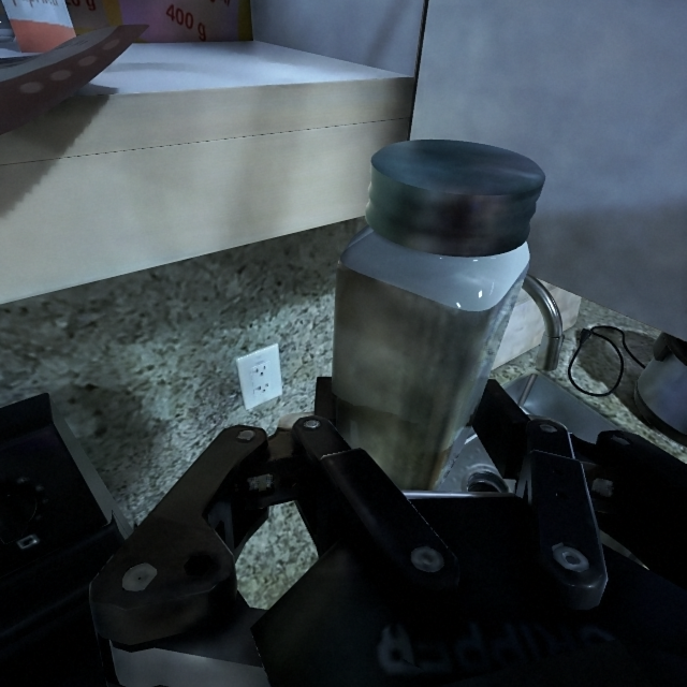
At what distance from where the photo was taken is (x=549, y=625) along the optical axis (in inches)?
2.61

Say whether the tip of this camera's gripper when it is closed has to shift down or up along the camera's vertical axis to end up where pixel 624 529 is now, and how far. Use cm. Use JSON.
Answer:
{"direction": "down", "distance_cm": 3.0}

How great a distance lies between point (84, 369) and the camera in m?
0.488

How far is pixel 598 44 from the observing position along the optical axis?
0.140 metres

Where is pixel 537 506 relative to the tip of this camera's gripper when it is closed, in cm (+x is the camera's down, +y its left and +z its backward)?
(1.1, -1.5, 8.9)

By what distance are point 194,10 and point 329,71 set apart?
13.8cm

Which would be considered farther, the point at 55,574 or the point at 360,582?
the point at 55,574

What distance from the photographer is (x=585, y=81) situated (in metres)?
0.147

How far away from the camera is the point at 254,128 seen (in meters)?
0.173

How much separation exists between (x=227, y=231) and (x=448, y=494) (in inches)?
5.98

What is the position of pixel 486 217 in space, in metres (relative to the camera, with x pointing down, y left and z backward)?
(-0.028, -0.032, -0.093)

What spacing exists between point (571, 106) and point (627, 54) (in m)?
0.021

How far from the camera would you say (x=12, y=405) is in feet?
1.416

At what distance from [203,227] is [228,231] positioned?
0.012 metres

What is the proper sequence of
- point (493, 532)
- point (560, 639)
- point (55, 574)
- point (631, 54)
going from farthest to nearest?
point (55, 574) > point (631, 54) > point (493, 532) > point (560, 639)

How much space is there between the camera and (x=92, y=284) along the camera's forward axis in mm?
440

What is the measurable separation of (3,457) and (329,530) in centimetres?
44.3

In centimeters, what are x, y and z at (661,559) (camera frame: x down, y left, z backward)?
(5.4, -8.0, -10.3)

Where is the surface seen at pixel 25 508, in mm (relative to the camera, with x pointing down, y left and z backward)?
(165, 318, -411)

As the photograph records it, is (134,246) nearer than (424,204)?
No

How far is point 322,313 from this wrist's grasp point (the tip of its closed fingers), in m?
0.502

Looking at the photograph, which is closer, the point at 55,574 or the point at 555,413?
the point at 55,574

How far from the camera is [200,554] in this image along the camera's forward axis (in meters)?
0.075

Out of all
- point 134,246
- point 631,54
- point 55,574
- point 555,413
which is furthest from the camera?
point 555,413

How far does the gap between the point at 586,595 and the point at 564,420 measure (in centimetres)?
106.9

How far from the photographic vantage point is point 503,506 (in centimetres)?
9.5

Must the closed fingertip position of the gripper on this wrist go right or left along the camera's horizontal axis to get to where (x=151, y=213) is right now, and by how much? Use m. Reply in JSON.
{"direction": "left", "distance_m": 0.104}
